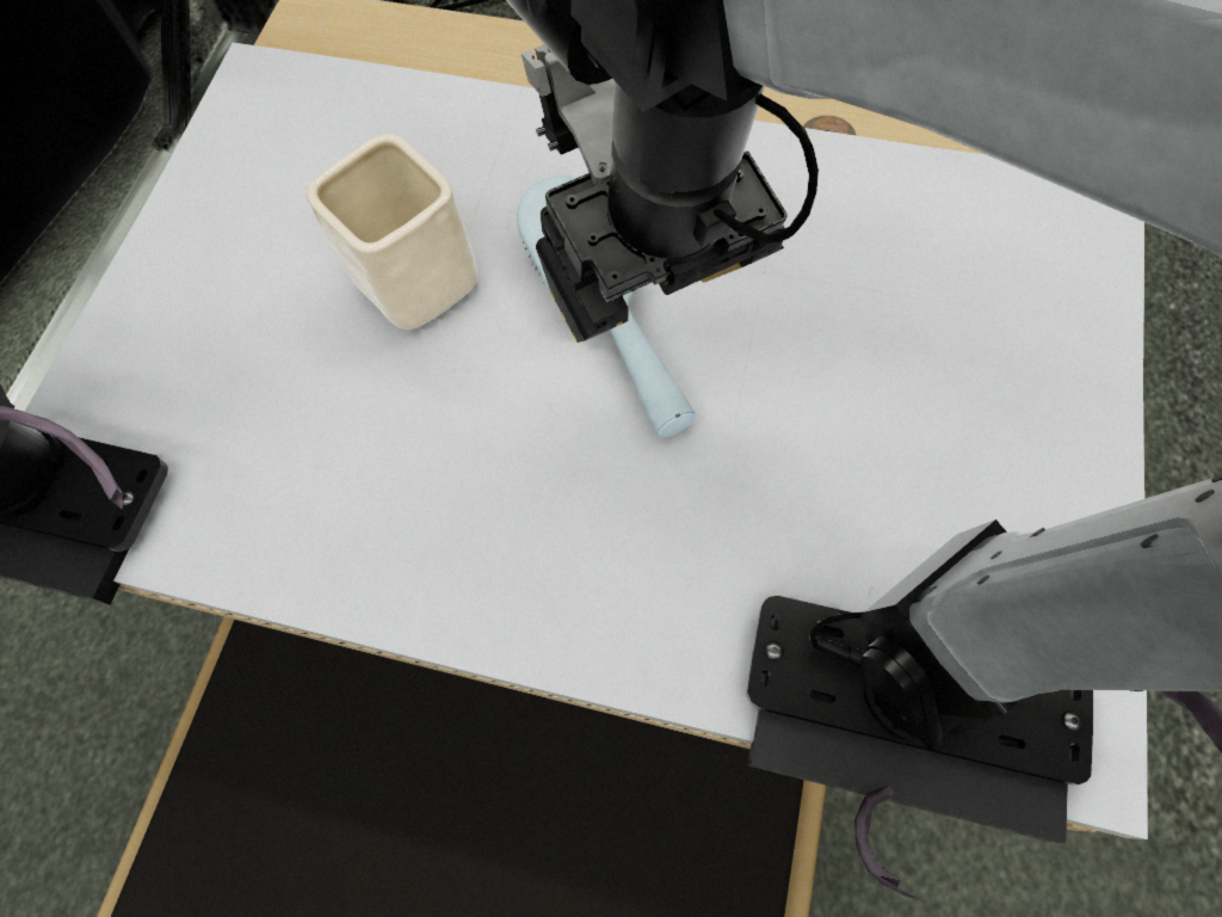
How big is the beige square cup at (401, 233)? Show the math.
Actual span ≈ 12.6 cm
Opposite edges: (348, 152), (450, 306)
Span in pixels = √((450 − 348)² + (306 − 152)²) = 185 px
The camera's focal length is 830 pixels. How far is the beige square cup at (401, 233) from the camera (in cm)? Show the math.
Distance = focal length × actual span ÷ span in pixels = 830 × 12.6 ÷ 185 = 56.5 cm
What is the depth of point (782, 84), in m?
0.230
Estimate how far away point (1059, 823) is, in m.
0.473
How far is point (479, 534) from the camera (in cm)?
56.7
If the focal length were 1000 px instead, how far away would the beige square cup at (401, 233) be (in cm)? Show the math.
Distance = focal length × actual span ÷ span in pixels = 1000 × 12.6 ÷ 185 = 68.1 cm
